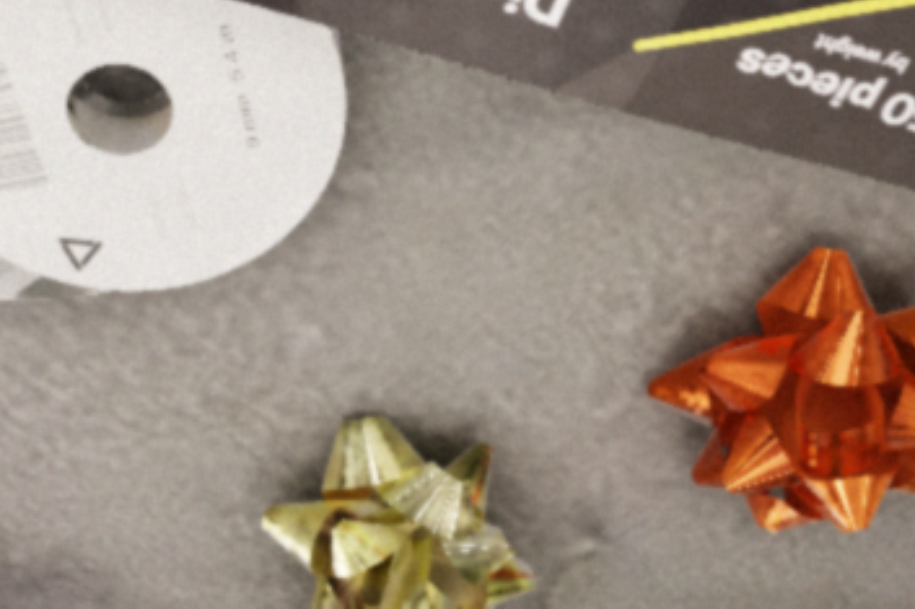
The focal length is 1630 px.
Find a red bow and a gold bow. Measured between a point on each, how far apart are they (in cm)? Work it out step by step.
Red bow: at (843, 366), depth ≈ 32.3 cm
Gold bow: at (374, 483), depth ≈ 35.5 cm
Offset in the image plane ≈ 9.6 cm
Depth offset = 35.5 - 32.3 = 3.2 cm
Distance = √(offset in the image plane² + depth offset²) = √(9.6² + 3.2²) = 10.1 cm
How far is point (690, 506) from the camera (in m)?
0.38
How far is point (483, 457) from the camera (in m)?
0.35
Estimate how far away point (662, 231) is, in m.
0.34
